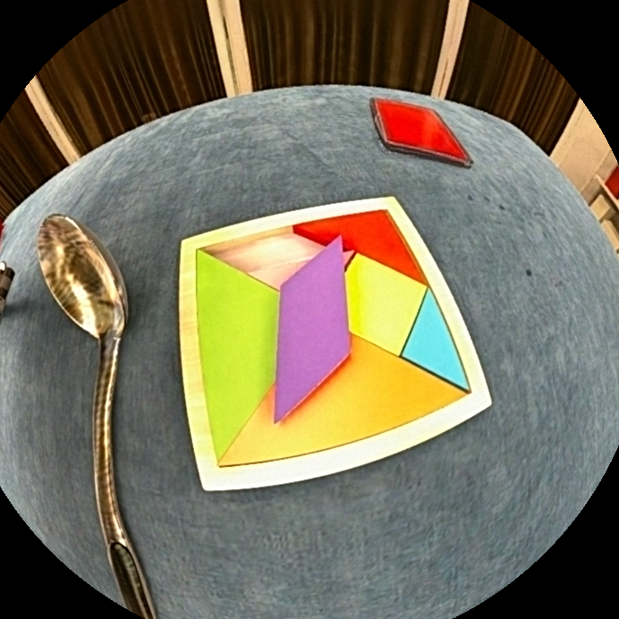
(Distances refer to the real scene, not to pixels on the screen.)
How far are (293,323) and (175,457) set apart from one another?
7.6cm

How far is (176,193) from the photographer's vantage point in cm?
13.9

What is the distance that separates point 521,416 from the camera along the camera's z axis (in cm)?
7.8

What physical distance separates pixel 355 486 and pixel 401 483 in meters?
0.02

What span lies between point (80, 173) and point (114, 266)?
31.6 centimetres

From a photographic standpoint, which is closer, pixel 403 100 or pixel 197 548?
pixel 197 548

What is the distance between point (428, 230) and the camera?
0.397 feet

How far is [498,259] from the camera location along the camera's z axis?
0.374ft

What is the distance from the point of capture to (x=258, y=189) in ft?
0.44

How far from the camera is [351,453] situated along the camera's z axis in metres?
0.07

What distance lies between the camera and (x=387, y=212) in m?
0.12

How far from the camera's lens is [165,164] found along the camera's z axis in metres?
0.16

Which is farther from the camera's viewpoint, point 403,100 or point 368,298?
point 403,100

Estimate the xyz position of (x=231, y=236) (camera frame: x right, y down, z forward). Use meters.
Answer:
(-0.038, -0.035, 0.109)

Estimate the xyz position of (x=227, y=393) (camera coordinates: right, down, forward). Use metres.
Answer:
(-0.029, 0.030, 0.080)

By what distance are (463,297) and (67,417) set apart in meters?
0.23
